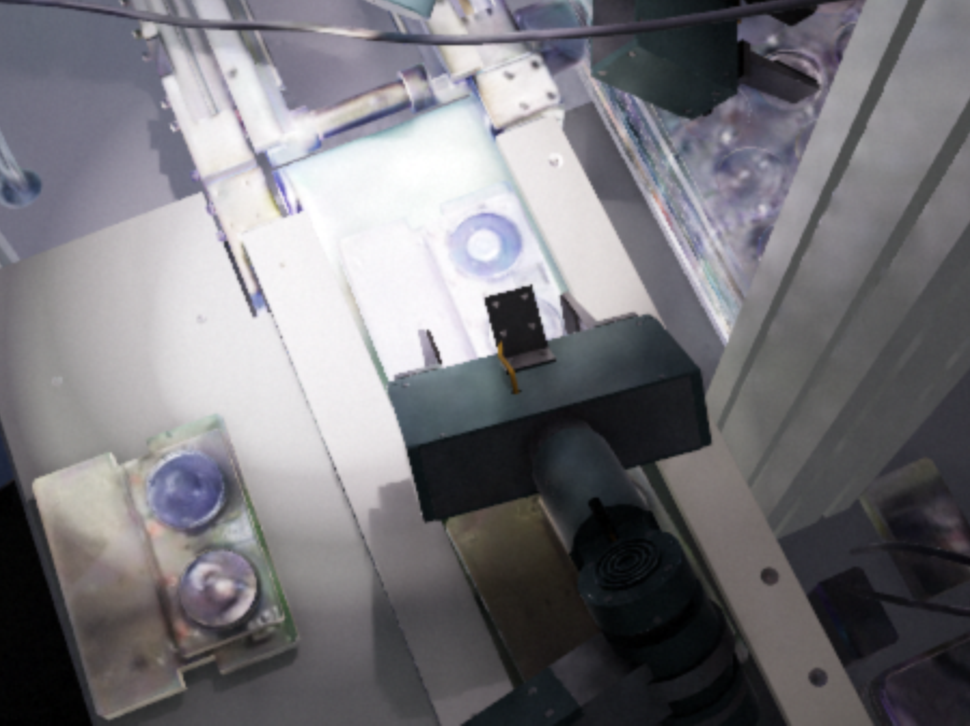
Planning a pinch grasp: is the mottled round disc at (212, 574) narrower than the 0.84 inches finger gap?
Answer:
nope
